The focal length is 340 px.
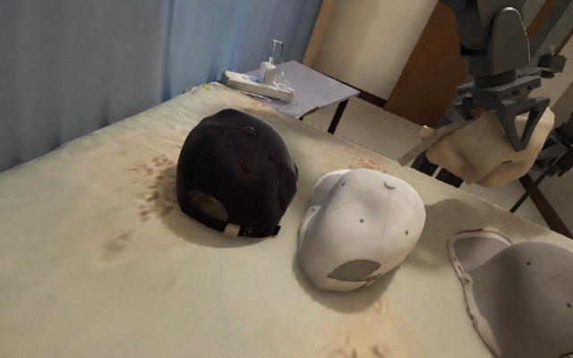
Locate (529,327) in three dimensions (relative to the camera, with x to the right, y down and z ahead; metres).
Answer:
(0.284, 0.173, 0.401)

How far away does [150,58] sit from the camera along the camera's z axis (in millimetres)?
588

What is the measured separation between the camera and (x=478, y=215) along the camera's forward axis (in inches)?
28.70

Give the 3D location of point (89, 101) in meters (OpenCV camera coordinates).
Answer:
(-0.286, -0.113, 0.499)

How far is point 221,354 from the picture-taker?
31.5cm

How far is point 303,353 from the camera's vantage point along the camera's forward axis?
34.2cm

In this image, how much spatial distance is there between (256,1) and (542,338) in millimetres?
1023

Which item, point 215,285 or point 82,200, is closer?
point 215,285

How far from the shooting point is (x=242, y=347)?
0.327 meters

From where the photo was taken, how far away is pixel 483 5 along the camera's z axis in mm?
451

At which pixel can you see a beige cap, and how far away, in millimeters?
[489, 153], 522 millimeters

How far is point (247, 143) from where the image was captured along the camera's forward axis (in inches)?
16.72

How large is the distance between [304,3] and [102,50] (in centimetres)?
141.6

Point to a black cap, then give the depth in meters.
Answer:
(259,173), 0.413 meters

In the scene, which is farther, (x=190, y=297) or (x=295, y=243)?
(x=295, y=243)

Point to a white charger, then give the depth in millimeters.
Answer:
(266, 71), 921 millimeters

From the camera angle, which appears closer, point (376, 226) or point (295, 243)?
point (376, 226)

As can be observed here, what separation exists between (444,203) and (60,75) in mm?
705

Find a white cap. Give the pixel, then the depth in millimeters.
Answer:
[341,235], 402 millimeters

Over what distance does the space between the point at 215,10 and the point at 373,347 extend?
71.1 cm

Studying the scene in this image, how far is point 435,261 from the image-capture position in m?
0.541
